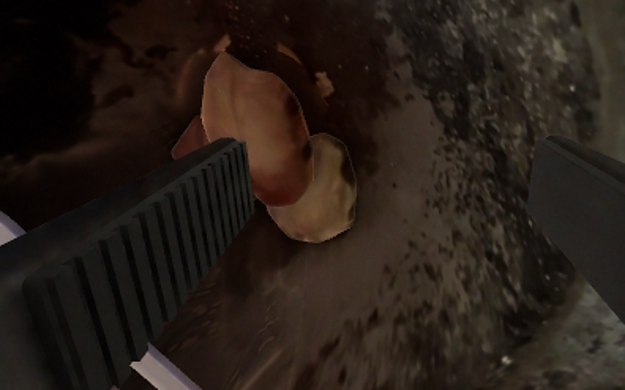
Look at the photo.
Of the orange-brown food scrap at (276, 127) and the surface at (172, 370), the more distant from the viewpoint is the orange-brown food scrap at (276, 127).
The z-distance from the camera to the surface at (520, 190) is 206 mm.
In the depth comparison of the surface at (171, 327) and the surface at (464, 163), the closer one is the surface at (464, 163).
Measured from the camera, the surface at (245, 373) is 341 mm away.
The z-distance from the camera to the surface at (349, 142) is 353 mm.
